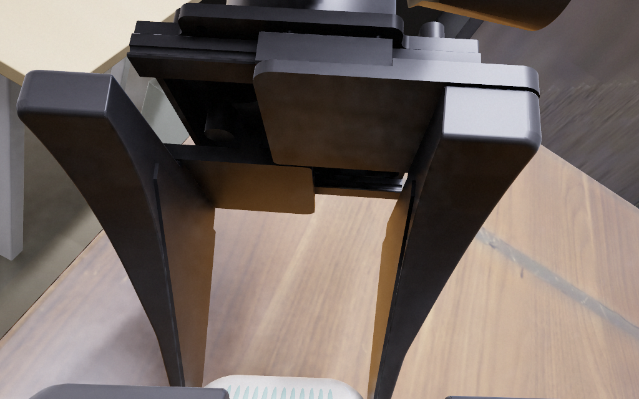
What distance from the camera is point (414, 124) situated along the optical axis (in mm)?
118

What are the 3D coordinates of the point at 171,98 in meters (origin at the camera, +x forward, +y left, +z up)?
(0.139, 0.042, 0.029)

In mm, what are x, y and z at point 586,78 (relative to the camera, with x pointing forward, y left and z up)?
(1692, -925, 420)

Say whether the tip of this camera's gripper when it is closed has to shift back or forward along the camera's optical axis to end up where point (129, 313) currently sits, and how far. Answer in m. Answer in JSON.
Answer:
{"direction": "forward", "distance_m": 0.120}

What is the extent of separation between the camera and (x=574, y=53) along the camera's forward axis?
1652 mm

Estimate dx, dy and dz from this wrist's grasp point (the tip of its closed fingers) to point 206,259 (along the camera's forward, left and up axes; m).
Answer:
(0.036, 0.043, 0.061)

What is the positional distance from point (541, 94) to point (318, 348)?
5.723 feet

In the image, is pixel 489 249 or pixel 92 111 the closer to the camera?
pixel 92 111

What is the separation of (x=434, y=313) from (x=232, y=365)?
6.35 inches

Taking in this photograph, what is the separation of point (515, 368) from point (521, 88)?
0.322 m

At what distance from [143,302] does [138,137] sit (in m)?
0.052

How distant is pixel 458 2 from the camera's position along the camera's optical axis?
0.180 metres

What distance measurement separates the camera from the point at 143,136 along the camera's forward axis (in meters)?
0.120

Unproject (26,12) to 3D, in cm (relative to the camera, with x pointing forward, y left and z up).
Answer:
(70.6, 42.3, 27.1)

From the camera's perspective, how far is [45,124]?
0.342 feet

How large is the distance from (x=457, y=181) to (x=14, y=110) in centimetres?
84.8

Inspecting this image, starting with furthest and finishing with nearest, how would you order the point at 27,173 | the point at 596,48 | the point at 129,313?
the point at 596,48
the point at 27,173
the point at 129,313

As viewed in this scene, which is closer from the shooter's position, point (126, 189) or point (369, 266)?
point (126, 189)

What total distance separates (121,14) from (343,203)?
60.9 centimetres

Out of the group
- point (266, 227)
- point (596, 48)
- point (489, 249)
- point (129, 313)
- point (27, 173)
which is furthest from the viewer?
point (596, 48)

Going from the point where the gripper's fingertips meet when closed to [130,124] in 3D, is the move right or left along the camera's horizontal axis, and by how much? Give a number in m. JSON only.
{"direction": "left", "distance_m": 0.045}

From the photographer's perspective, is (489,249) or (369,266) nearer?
(369,266)

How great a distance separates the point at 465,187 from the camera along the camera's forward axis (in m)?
0.112

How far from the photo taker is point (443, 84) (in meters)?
0.101

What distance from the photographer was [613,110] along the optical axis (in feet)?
5.691

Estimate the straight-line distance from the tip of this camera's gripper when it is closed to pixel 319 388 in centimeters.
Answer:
2.6

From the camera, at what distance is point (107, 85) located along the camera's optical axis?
0.334 ft
